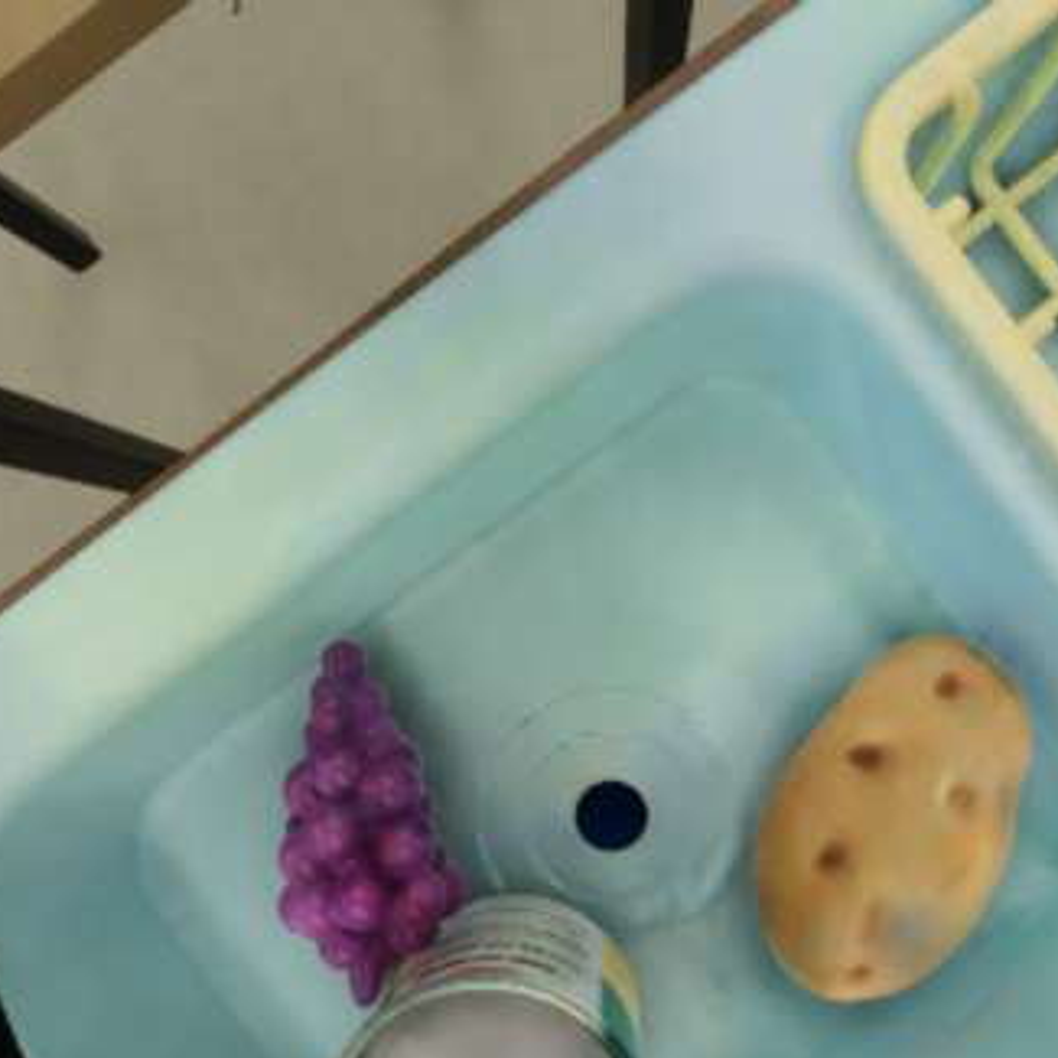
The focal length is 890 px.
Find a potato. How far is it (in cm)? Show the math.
Location: (955, 753)
Endpoints: (809, 988), (979, 648)
Apparent size = √((979 - 809)² + (988 - 648)²) = 380 px
Physical size ≈ 8.2 cm
Depth = focal length · physical size / apparent size = 890 · 8.2 / 380 = 19.2 cm
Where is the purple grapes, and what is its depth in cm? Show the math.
Location: (353, 854)
Endpoints: (277, 851), (432, 795)
Apparent size = √((432 - 277)² + (851 - 795)²) = 165 px
Physical size ≈ 3.5 cm
Depth = focal length · physical size / apparent size = 890 · 3.5 / 165 = 18.9 cm
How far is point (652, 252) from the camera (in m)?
0.159
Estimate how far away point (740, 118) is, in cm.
15.9
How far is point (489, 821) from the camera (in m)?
0.223
